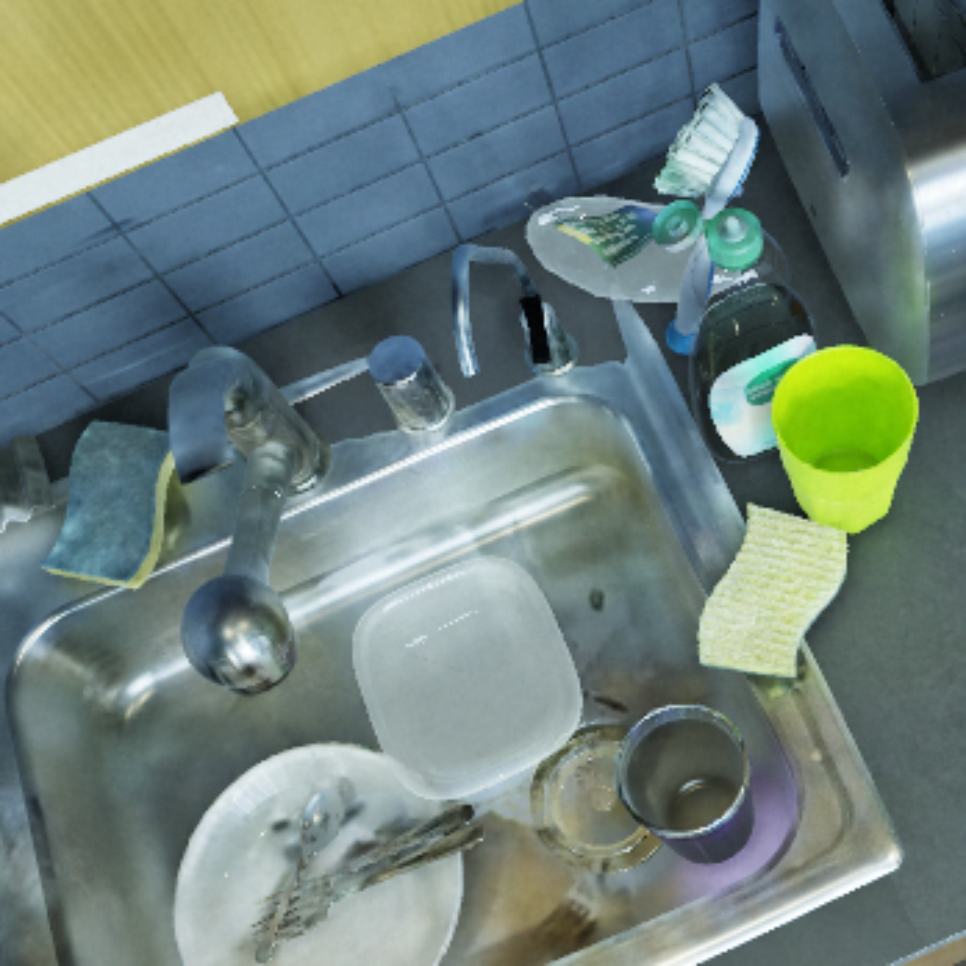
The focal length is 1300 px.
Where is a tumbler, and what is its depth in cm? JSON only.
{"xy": [709, 764], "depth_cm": 91.6}
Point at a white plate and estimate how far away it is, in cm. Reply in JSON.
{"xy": [417, 914], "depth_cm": 94.3}
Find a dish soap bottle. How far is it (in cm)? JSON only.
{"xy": [731, 390], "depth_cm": 79.4}
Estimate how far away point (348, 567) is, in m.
1.02
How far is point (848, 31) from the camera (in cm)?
74.1
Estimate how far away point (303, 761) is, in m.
0.97
